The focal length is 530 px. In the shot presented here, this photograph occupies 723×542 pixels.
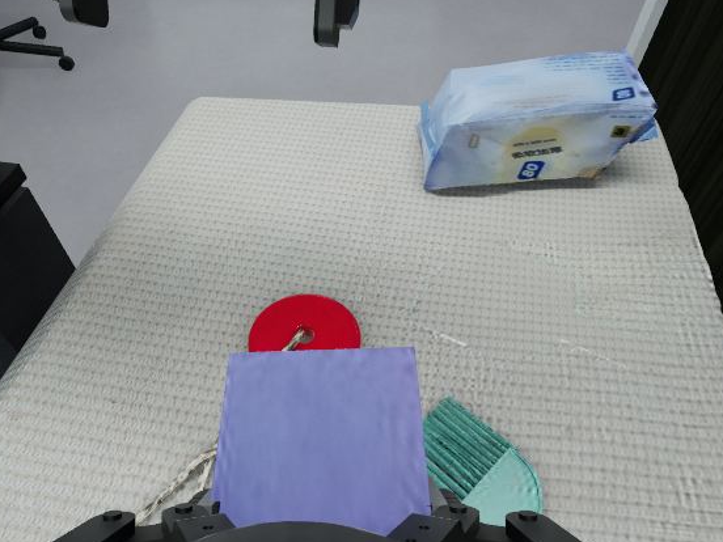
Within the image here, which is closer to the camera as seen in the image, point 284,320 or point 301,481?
point 301,481

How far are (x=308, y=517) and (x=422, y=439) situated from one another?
0.04 m

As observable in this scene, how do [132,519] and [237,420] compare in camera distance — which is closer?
[132,519]

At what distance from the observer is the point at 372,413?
6.90 inches

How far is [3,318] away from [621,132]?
2.344 ft

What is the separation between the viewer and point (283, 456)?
167 millimetres

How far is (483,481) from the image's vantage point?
0.38 meters

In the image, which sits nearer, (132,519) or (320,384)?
(132,519)

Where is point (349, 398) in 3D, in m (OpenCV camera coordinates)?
(-0.004, 0.044, 0.179)

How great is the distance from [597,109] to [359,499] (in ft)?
1.74

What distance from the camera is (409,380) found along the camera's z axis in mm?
183

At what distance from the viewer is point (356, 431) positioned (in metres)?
0.17

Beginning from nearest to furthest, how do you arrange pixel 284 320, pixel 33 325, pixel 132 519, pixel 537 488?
pixel 132 519
pixel 537 488
pixel 284 320
pixel 33 325

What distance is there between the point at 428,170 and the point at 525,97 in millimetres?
125

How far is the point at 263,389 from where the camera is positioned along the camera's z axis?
0.18 meters

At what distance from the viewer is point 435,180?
595mm

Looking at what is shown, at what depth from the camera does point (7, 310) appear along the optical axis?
23.20 inches

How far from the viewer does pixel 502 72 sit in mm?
613

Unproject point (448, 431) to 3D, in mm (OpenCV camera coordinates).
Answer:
(67, 124, 401)

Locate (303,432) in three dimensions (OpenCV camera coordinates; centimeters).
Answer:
(-1.9, 5.4, 17.1)

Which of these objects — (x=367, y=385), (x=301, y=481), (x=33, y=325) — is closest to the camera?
(x=301, y=481)
